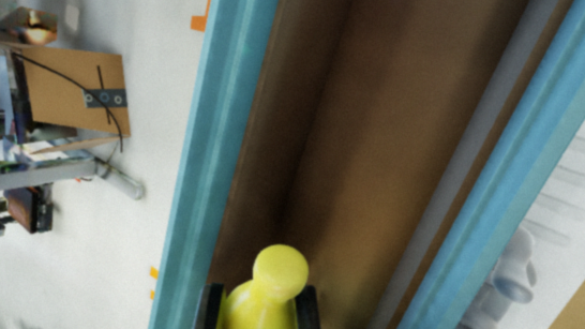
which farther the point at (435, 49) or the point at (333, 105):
point at (333, 105)
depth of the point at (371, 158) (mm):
155
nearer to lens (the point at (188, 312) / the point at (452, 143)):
point at (452, 143)
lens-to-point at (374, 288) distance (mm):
163
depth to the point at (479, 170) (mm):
99
